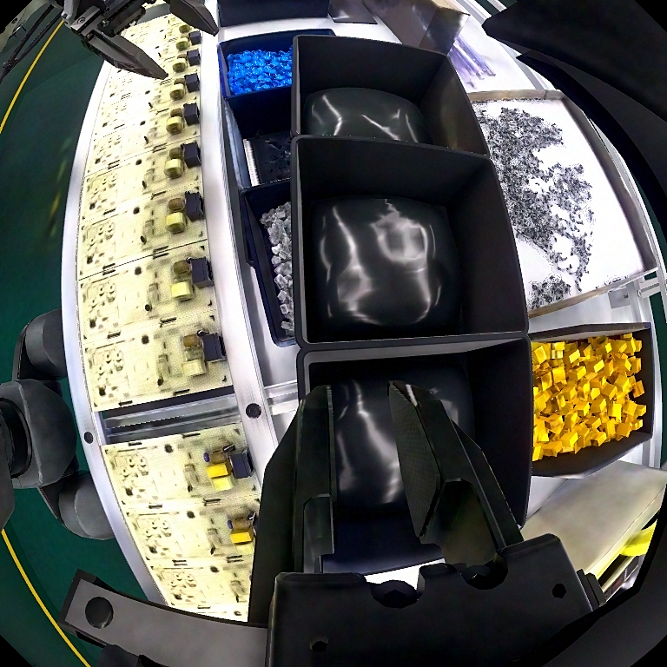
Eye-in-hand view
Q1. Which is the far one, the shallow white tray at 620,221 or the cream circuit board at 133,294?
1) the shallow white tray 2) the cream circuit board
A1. 1) the shallow white tray

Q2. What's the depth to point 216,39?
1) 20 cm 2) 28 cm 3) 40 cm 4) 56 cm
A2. 2) 28 cm

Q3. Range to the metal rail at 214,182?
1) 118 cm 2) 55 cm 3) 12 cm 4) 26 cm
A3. 4) 26 cm

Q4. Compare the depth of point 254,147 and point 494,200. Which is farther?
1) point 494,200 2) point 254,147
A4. 2) point 254,147

